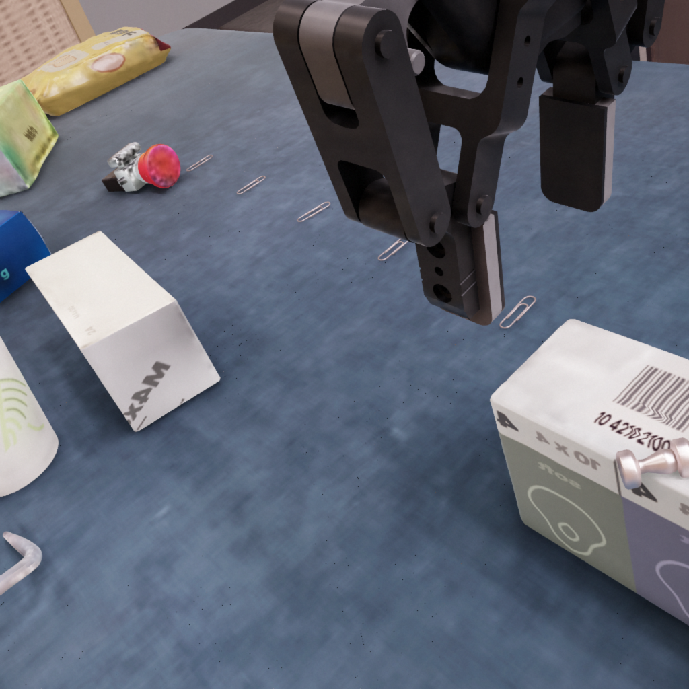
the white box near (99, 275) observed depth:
47.1 centimeters
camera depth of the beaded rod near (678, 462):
23.2 centimeters
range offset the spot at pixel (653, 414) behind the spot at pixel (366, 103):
9.5 centimeters
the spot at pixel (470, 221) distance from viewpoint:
20.0 centimeters
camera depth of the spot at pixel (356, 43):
15.0 centimeters
